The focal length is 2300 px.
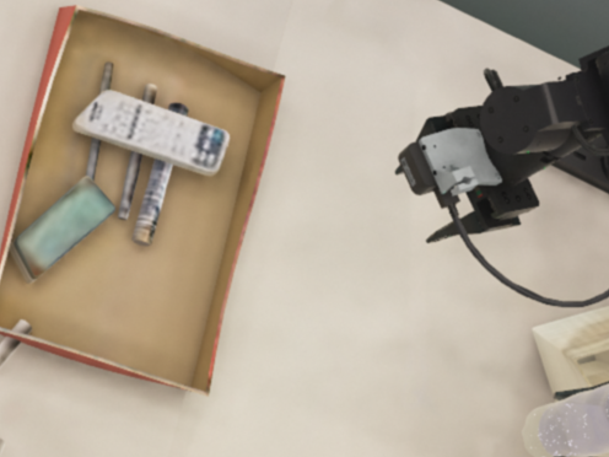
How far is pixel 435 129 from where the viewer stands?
6.623ft

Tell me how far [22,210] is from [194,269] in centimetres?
18.0

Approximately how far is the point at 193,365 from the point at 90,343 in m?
0.105

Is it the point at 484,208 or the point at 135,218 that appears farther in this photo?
the point at 135,218

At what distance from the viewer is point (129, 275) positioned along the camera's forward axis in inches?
88.47

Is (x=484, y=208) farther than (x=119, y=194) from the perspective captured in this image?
No

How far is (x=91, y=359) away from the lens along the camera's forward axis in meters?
2.155

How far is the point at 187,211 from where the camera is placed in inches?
89.84

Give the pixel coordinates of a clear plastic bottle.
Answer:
[572,423]

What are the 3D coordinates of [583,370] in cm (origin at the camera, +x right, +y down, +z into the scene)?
(28.8, 14.6, 236.5)

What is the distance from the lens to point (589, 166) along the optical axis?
2.414m

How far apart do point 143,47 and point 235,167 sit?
0.500ft

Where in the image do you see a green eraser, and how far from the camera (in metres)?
(41, 253), 2.188 metres

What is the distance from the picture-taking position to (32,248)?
2.186 m

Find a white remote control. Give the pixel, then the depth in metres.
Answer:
[160,135], 2.244 metres

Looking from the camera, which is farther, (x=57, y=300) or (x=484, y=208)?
(x=57, y=300)

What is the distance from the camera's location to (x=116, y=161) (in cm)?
226.9

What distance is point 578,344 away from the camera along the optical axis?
2.347 meters

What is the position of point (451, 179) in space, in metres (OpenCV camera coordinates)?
(0.124, -0.041, 1.935)

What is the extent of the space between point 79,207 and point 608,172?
1.880 ft
